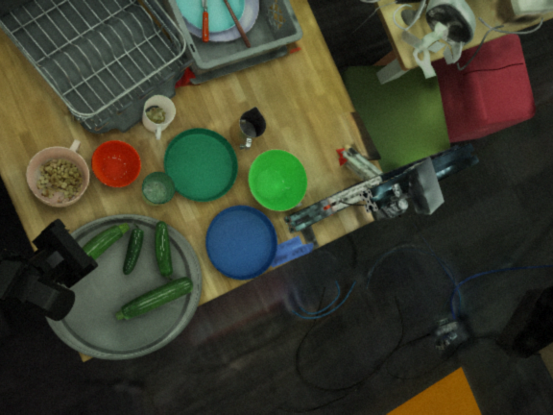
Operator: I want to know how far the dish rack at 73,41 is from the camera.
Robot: 1.35 m.
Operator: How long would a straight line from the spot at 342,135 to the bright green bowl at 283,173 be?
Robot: 0.21 m.
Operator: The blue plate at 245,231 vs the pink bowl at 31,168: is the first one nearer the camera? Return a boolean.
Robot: False
